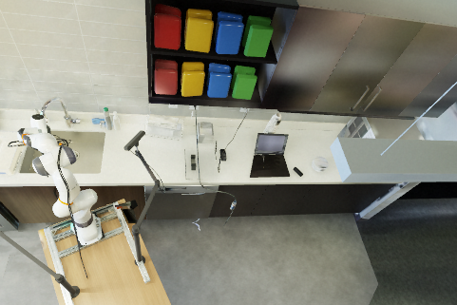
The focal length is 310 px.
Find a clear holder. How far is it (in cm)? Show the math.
Position in the image: (161, 123)
Endpoints: (145, 124), (183, 129)
Apparent span = √((183 − 145)² + (129 − 124)²) = 38 px
Physical span ≈ 30.6 cm
Depth = focal length × physical span ÷ apparent span = 310 × 30.6 ÷ 38 = 249.6 cm
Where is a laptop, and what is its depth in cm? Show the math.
Position in the image: (274, 147)
Endpoints: (269, 133), (269, 177)
Apparent span = 177 − 133 = 44 px
Physical span ≈ 37.7 cm
Depth = focal length × physical span ÷ apparent span = 310 × 37.7 ÷ 44 = 265.6 cm
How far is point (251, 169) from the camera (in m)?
2.60
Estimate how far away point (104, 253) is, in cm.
214.7
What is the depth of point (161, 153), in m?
2.53
